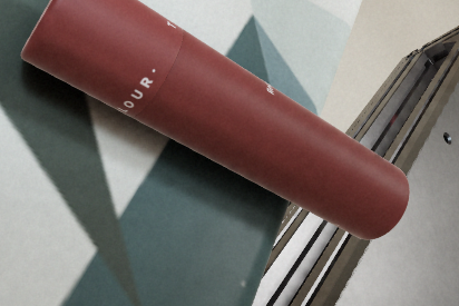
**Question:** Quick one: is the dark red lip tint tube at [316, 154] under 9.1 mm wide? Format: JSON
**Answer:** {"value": false}

